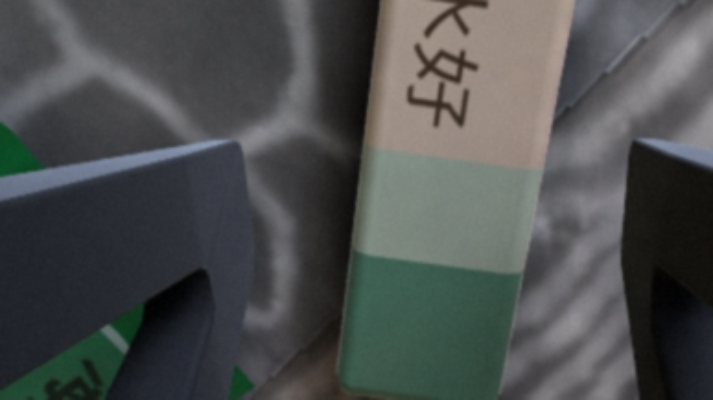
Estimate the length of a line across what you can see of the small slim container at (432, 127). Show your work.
Actual size ~ 2.0 cm
Endpoints: (366, 119), (548, 141)
Size in the image = sqrt((548 - 366)**2 + (141 - 119)**2) = 183 px
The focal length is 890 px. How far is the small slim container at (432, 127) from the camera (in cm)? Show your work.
Distance from the camera = focal length * actual size / size in the image = 890 * 2.0 / 183 = 9.7 cm
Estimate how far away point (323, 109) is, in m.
0.11
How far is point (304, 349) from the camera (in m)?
0.12
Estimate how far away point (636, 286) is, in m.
0.08
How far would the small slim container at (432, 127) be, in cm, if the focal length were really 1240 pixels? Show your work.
Distance from the camera = focal length * actual size / size in the image = 1240 * 2.0 / 183 = 13.6 cm
